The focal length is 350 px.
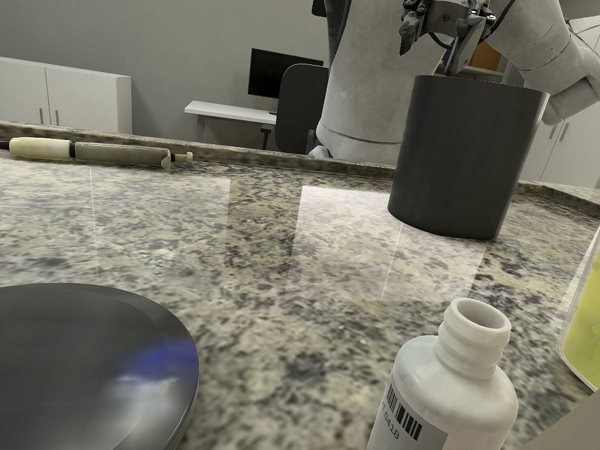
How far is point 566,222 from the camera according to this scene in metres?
0.530

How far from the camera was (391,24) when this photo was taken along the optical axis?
660mm

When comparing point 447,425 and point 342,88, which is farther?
point 342,88

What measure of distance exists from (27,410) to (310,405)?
10.5 cm

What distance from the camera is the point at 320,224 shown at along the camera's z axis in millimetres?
367

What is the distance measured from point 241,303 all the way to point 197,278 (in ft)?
0.131

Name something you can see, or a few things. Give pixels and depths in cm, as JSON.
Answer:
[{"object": "white bottle", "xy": [437, 414], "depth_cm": 10.2}, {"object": "beige pipette", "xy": [25, 146], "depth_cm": 40.9}, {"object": "dark grey container", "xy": [479, 166], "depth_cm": 35.8}]

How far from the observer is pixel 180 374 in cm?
14.1

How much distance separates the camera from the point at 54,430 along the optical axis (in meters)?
0.112

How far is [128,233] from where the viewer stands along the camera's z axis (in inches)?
11.09

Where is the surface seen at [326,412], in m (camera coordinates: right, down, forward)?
(0.011, 0.082, 0.154)

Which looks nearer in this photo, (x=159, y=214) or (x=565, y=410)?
(x=565, y=410)

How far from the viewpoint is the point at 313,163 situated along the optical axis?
0.581 m

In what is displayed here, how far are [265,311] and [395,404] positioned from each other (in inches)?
4.44

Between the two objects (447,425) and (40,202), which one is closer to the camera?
(447,425)

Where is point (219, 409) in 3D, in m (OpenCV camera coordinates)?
(-0.034, 0.077, 0.147)

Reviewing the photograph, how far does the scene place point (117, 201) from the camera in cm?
34.1

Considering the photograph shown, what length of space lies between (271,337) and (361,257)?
13.7 centimetres
